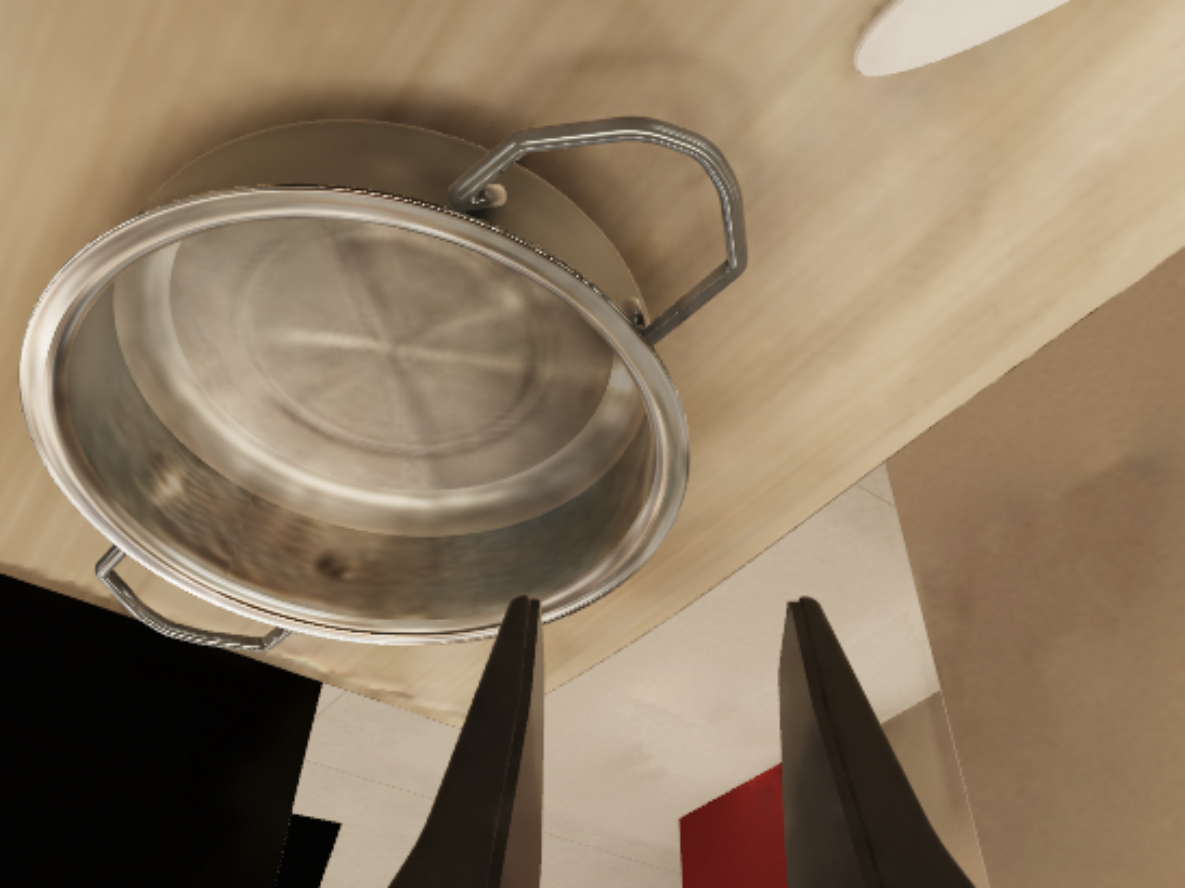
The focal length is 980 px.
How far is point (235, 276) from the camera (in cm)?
16.3
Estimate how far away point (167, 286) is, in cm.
16.5
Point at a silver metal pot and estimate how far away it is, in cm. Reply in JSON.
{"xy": [443, 410], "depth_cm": 18.5}
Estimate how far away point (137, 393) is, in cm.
17.1
